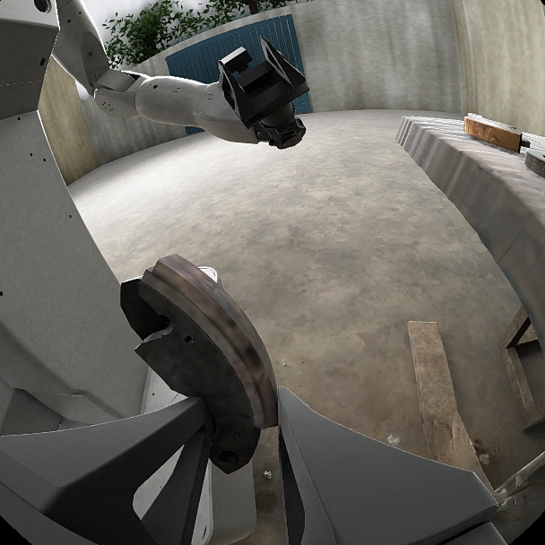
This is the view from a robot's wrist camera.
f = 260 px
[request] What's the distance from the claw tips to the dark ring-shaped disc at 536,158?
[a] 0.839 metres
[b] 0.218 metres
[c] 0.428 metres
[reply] b
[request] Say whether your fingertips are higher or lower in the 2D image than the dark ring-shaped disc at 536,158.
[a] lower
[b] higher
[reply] a
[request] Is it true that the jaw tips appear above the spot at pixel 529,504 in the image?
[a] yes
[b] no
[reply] a
